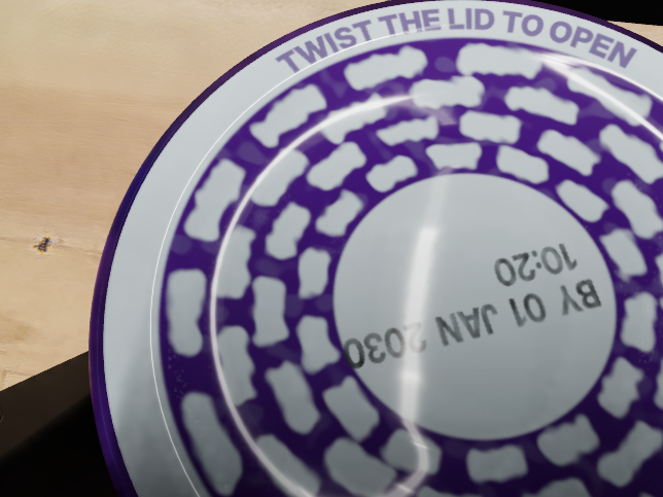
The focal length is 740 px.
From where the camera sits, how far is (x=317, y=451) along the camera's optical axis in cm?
5.9

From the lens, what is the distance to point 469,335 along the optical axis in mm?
62

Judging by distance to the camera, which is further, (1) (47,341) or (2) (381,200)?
(1) (47,341)

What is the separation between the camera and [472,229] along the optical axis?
65 mm

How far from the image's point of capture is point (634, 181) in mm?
67

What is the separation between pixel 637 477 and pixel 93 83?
33.0cm

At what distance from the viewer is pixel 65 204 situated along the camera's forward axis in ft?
1.046

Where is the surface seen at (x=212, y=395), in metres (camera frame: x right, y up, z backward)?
(-0.010, -0.012, -0.060)

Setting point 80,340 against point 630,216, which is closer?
point 630,216

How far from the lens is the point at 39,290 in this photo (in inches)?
11.94

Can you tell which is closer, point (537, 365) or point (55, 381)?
point (537, 365)

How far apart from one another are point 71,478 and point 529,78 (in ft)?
0.198

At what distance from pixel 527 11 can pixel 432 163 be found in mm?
19

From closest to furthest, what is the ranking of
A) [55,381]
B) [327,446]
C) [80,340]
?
[327,446], [55,381], [80,340]

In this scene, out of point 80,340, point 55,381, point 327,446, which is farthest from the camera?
point 80,340

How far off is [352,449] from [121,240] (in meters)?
0.027

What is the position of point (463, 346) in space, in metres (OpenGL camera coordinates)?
(0.011, -0.008, -0.061)

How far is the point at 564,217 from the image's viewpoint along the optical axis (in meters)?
0.065

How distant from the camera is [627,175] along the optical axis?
67 millimetres

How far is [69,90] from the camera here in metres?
0.343

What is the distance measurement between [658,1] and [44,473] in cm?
74.0

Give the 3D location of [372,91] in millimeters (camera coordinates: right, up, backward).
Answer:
(4, 15, -71)
